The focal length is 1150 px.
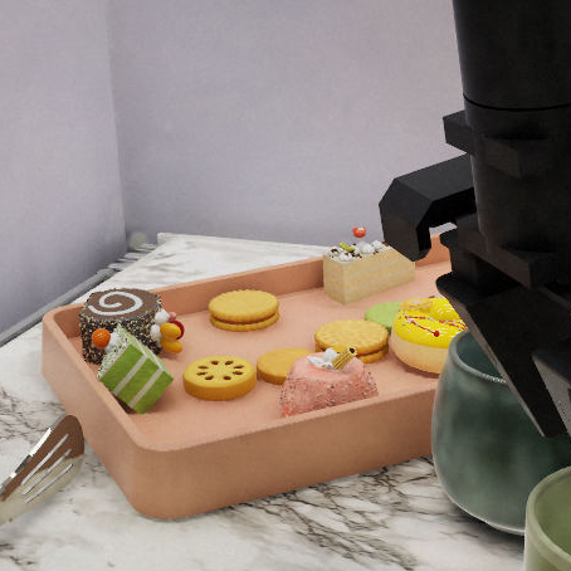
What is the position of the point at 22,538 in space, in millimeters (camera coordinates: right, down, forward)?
(-137, 132, 594)

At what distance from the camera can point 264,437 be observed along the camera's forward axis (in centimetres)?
61.3

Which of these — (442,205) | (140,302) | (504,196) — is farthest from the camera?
(140,302)

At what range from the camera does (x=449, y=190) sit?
1.540ft

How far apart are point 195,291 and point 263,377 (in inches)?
5.02

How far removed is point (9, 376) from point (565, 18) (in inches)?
20.46

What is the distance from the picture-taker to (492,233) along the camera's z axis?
41.0 cm

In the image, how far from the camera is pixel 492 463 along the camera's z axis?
55.4 centimetres

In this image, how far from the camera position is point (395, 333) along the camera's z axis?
0.725 meters

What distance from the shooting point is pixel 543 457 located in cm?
54.5

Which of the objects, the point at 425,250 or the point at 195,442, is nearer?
the point at 425,250

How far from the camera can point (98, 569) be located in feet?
1.861

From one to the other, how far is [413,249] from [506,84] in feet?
0.371

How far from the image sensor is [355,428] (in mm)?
635

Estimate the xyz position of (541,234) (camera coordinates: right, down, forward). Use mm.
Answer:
(86, -17, 395)

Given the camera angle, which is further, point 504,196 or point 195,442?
point 195,442

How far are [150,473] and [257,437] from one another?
0.060m

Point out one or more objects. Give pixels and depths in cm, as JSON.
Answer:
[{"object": "green cake slice", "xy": [126, 364], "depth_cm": 67.0}, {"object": "yellow round cookie", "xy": [243, 372], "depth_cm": 70.2}, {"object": "sandwich cookie", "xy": [242, 307], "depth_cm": 79.2}, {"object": "cream-coloured cake slice", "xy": [346, 268], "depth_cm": 81.6}]
